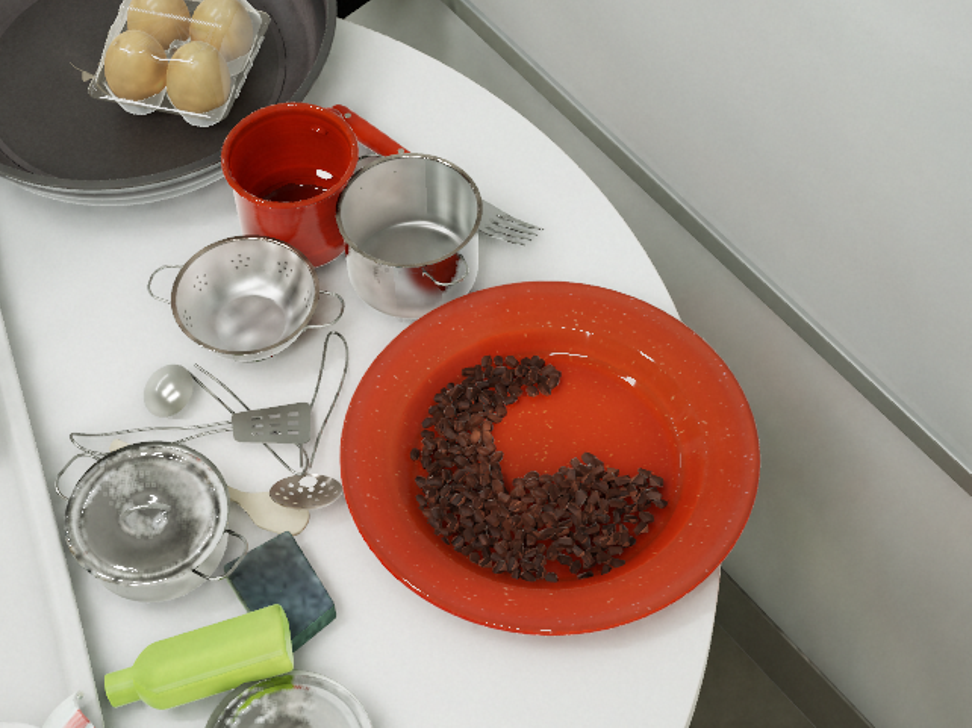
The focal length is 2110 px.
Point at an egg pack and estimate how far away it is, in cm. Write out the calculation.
Location: (196, 49)
Edges: (115, 22), (246, 75)
Apparent size = √((246 − 115)² + (75 − 22)²) = 141 px
Actual size ≈ 9.9 cm
Distance = focal length × actual size / apparent size = 2110 × 9.9 / 141 = 148.1 cm
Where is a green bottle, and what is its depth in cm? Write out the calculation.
Location: (244, 639)
Edges: (106, 692), (290, 635)
Apparent size = √((290 − 106)² + (692 − 635)²) = 193 px
Actual size ≈ 11.4 cm
Distance = focal length × actual size / apparent size = 2110 × 11.4 / 193 = 124.6 cm
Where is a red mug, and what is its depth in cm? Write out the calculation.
Location: (286, 185)
Edges: (277, 239), (297, 103)
Apparent size = √((297 − 277)² + (239 − 103)²) = 137 px
Actual size ≈ 9.5 cm
Distance = focal length × actual size / apparent size = 2110 × 9.5 / 137 = 146.3 cm
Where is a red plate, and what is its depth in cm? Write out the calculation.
Location: (704, 435)
Edges: (339, 457), (759, 457)
Apparent size = 759 − 339 = 420 px
Actual size ≈ 26.1 cm
Distance = focal length × actual size / apparent size = 2110 × 26.1 / 420 = 131.1 cm
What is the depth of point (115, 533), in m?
1.272
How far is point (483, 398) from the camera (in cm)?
135.5
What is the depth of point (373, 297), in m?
1.397
